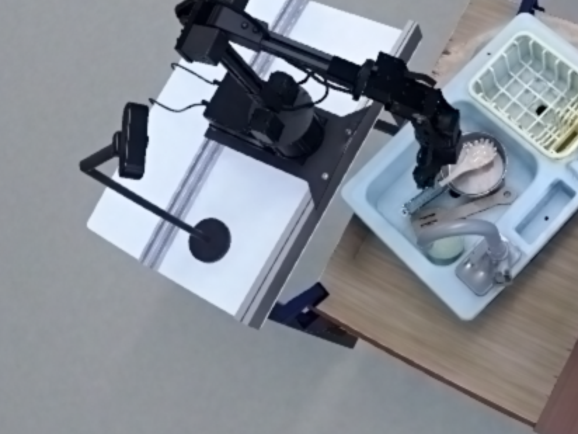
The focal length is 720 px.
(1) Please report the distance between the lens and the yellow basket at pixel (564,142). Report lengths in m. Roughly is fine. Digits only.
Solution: 0.96
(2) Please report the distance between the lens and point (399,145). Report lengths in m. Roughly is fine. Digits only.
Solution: 1.02
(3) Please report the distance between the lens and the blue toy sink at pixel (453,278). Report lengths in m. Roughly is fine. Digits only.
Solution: 0.94
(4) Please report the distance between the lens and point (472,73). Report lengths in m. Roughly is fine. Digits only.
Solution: 1.01
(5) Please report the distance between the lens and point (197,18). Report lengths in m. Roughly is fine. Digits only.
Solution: 0.80
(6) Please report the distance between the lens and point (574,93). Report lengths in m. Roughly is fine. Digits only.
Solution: 0.99
